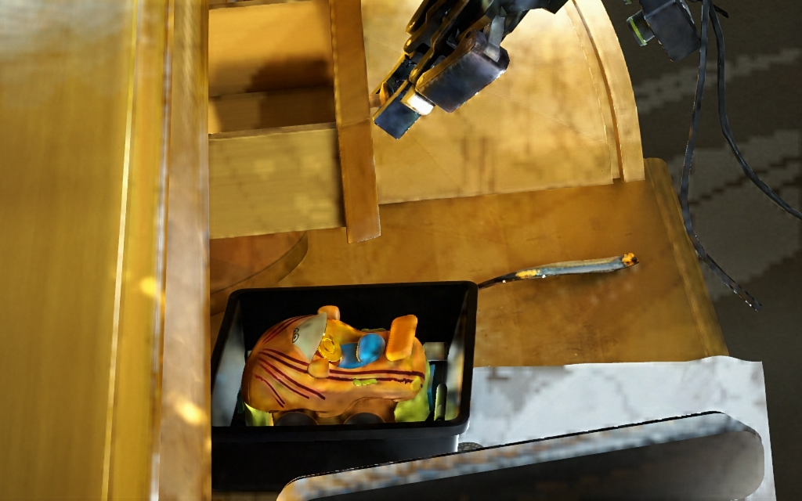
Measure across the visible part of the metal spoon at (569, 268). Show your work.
Physical size ~ 11.4 cm
Edges: (484, 281), (638, 259)
Size in the image = sqrt((638 - 484)**2 + (281 - 259)**2) = 156 px
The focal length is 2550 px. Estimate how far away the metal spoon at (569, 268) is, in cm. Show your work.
Distance from the camera = focal length * physical size / size in the image = 2550 * 11.4 / 156 = 186.3 cm
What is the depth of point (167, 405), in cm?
101.6
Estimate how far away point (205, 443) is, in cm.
101.3
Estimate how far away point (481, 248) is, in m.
1.825
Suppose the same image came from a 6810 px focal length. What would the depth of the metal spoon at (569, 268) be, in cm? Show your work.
Distance from the camera = focal length * physical size / size in the image = 6810 * 11.4 / 156 = 497.7 cm
